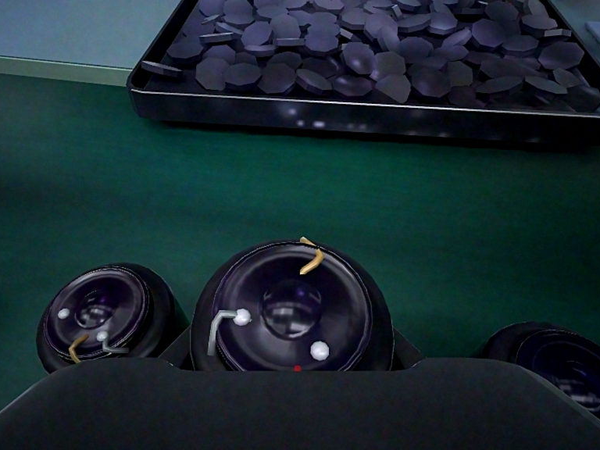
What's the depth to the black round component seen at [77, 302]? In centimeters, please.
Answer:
16.0 centimeters.
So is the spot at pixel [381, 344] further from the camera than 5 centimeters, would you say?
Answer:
Yes.
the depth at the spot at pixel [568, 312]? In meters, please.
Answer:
0.268 meters.
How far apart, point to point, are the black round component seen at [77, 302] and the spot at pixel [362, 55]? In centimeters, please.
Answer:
34.1 centimeters.
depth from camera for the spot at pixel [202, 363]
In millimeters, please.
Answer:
99 millimeters.
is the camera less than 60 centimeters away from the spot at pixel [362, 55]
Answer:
Yes.
